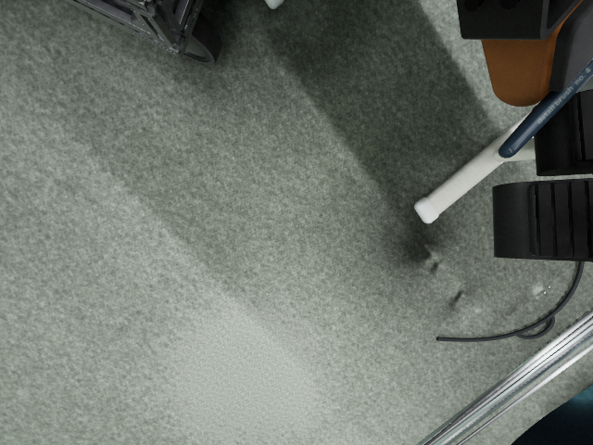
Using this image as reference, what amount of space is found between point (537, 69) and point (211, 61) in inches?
25.84

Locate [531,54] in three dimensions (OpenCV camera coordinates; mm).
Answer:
(64, -46, 70)

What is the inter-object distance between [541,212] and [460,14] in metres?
0.06

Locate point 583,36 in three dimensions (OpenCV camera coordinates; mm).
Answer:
(72, -47, 65)

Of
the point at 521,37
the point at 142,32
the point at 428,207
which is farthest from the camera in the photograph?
the point at 428,207

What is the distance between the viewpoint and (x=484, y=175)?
2.404 ft

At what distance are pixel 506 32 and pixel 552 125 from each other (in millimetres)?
38

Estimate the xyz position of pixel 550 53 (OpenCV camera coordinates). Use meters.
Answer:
(0.066, -0.044, 0.067)

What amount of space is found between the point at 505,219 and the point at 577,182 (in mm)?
18

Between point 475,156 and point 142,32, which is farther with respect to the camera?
point 475,156

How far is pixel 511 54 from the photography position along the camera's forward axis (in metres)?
0.07

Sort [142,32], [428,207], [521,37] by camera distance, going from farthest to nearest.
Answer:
[428,207], [142,32], [521,37]

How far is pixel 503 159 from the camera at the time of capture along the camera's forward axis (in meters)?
0.70

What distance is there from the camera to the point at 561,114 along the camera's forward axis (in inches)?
3.18

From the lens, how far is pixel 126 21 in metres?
0.35

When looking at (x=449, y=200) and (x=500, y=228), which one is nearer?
(x=500, y=228)

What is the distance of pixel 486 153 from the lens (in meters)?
0.72

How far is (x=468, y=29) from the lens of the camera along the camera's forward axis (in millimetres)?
71

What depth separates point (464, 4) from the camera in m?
0.06

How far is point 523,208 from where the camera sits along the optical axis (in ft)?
0.25

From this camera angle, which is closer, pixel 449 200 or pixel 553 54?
pixel 553 54

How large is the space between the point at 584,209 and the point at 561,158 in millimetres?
20
